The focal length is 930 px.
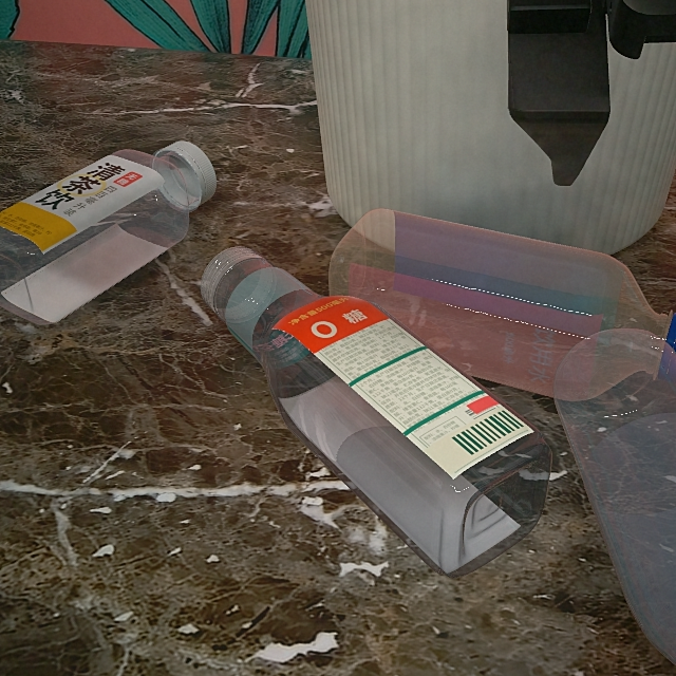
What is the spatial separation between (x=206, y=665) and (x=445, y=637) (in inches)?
3.47

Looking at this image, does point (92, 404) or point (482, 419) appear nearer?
point (482, 419)

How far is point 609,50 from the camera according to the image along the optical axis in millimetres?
448

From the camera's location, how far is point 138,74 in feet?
2.586

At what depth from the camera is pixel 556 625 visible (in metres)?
0.349

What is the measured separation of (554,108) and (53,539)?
28.2 centimetres

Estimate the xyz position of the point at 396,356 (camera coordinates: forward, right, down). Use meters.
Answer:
(0.386, 0.024, 0.008)

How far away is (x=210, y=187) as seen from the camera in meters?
0.579

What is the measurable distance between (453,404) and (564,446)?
88mm

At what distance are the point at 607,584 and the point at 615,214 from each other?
0.234m

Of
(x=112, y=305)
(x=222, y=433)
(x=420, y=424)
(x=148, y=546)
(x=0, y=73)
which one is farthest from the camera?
(x=0, y=73)

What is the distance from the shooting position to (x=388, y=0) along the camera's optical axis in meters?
0.452

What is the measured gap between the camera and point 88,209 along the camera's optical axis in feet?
1.645

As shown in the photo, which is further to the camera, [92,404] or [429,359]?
[92,404]

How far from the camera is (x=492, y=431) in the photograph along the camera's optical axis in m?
0.350

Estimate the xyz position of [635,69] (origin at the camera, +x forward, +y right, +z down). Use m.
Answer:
(0.460, 0.147, -0.133)

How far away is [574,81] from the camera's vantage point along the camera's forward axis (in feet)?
0.672
